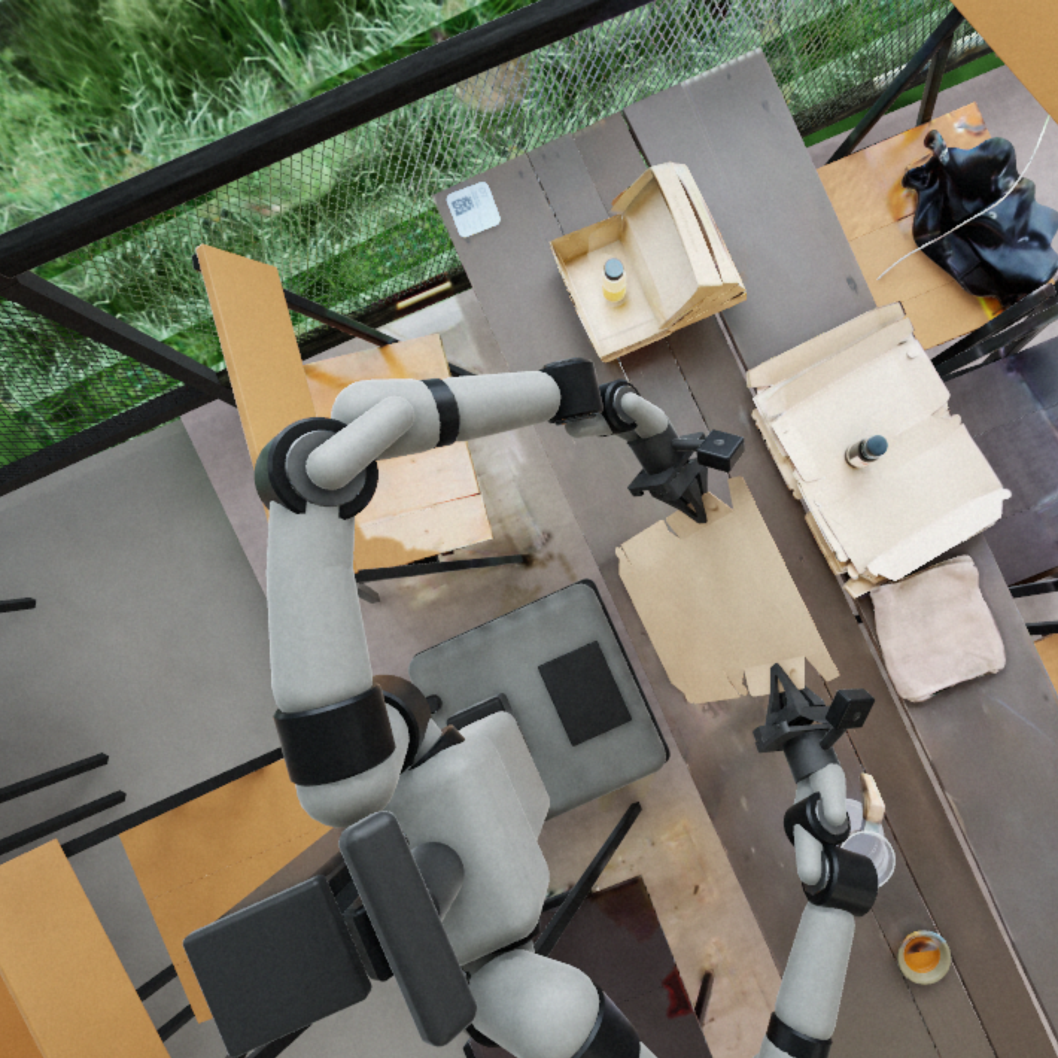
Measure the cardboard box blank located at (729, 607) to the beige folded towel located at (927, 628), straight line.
395 millimeters.
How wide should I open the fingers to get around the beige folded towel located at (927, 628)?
184 millimeters.
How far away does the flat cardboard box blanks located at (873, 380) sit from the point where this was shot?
1147 millimeters.
